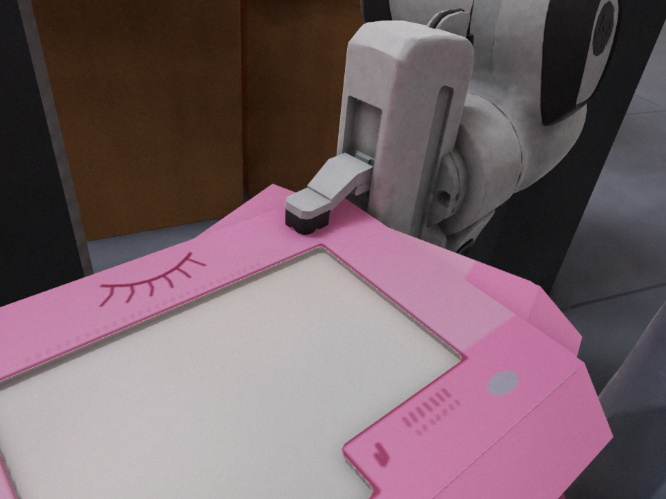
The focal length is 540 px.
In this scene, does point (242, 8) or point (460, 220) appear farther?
point (242, 8)

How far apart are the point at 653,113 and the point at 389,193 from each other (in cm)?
150.7

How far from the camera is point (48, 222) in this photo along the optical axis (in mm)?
436

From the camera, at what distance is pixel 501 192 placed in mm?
353

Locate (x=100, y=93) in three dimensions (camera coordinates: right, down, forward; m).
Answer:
(-0.305, -0.204, 0.710)

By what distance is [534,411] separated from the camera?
0.201 m

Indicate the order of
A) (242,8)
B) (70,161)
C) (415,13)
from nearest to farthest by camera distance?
(415,13) < (70,161) < (242,8)

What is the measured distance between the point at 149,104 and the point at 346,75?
549 mm

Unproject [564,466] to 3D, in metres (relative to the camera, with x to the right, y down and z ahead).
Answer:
(0.080, 0.075, 0.186)

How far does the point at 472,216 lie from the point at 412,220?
39 mm

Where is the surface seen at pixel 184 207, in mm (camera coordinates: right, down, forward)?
(-236, -67, 862)

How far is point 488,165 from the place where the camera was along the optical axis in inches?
13.00

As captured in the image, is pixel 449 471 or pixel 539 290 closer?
pixel 449 471

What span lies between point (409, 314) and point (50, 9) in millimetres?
621

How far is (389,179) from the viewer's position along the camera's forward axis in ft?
0.956

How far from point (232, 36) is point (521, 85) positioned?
50.3cm

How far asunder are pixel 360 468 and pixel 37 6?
2.202ft

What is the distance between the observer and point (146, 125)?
0.760m

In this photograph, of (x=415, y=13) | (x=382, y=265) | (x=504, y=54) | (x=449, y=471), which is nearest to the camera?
(x=449, y=471)

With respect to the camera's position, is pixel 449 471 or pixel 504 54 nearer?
pixel 449 471

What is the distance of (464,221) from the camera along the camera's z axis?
353mm

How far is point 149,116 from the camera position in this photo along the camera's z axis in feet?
2.476

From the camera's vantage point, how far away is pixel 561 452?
0.190m
